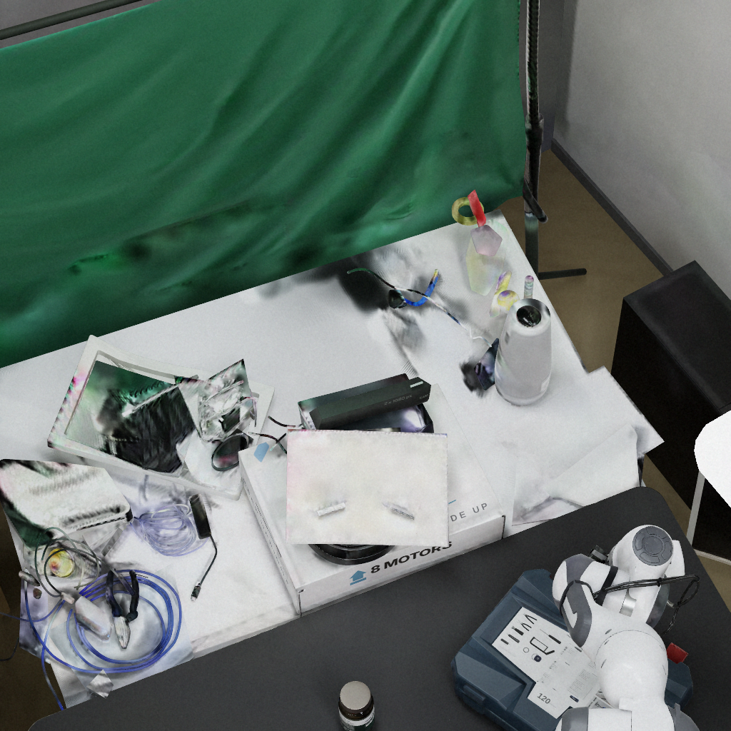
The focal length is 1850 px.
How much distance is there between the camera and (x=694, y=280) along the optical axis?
13.848 ft

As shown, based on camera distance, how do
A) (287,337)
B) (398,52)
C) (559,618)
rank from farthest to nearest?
(287,337)
(398,52)
(559,618)

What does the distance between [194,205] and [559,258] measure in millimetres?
1381

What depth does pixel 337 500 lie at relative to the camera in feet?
11.261

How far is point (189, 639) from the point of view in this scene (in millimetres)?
3505

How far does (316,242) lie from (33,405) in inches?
28.08

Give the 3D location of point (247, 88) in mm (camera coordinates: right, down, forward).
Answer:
(-227, -531, 3559)

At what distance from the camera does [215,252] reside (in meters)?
3.943

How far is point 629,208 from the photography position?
4820 mm

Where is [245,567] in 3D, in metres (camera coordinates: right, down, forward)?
(-0.231, 0.392, 3.587)

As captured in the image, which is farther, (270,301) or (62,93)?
(270,301)

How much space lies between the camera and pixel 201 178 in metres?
3.729

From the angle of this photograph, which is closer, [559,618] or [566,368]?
[559,618]

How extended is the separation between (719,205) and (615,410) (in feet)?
2.809

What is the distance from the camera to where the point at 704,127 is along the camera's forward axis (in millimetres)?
4278

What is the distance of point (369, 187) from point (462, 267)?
0.264 meters

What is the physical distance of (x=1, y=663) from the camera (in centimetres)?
426.4
